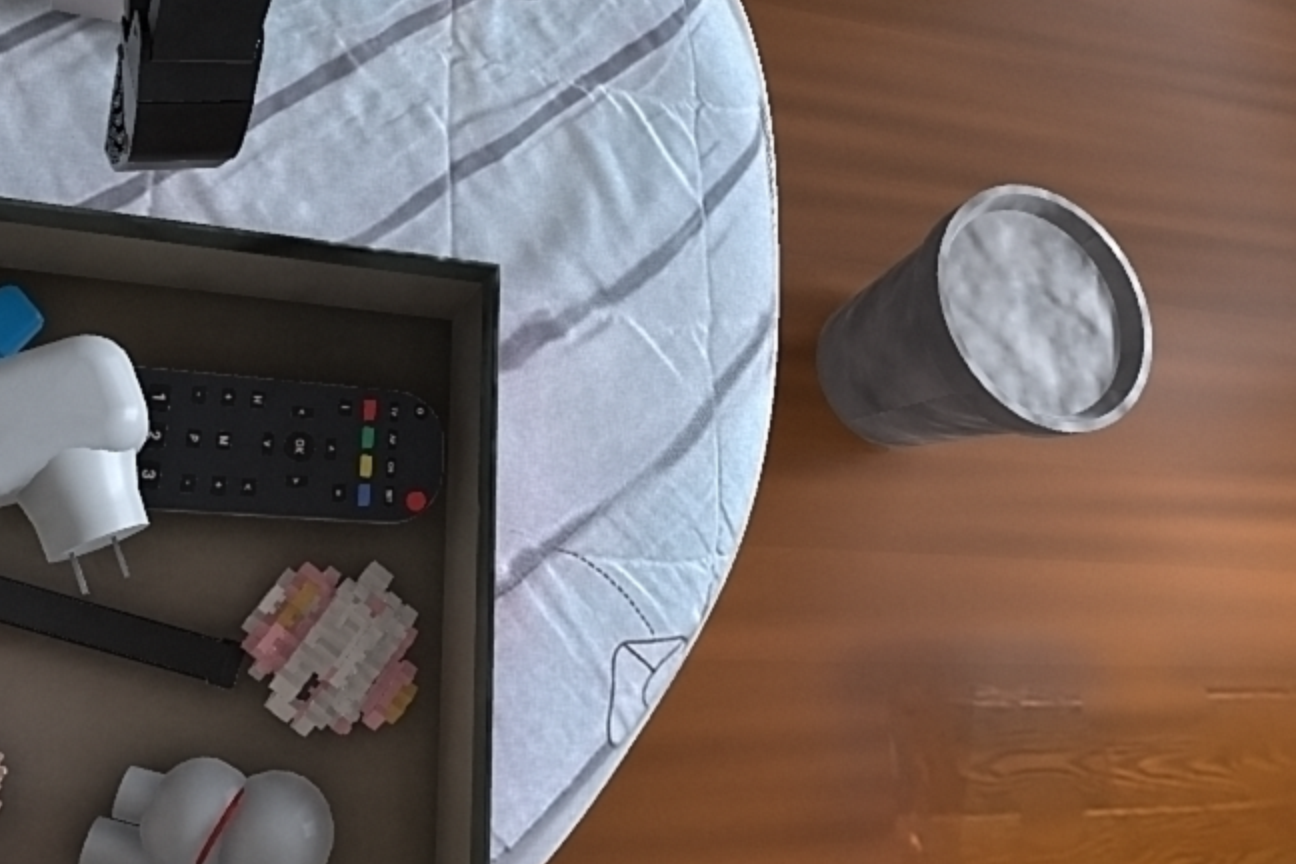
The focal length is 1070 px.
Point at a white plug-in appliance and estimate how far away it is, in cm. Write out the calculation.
Location: (83, 389)
Endpoints: (14, 354), (80, 553)
Apparent span = sqrt((80 - 14)^2 + (553 - 354)^2) = 210 px
Real span ≈ 6.0 cm
Depth = focal length * real span / apparent span = 1070 * 6.0 / 210 = 30.6 cm
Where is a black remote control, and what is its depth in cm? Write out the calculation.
Location: (259, 435)
Endpoints: (282, 517), (290, 380)
Apparent span = sqrt((290 - 282)^2 + (517 - 380)^2) = 137 px
Real span ≈ 4.6 cm
Depth = focal length * real span / apparent span = 1070 * 4.6 / 137 = 35.9 cm
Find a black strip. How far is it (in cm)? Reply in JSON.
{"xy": [31, 607], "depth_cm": 32.4}
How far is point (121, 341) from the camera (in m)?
0.36
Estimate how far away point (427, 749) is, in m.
0.35
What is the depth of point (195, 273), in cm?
36.1
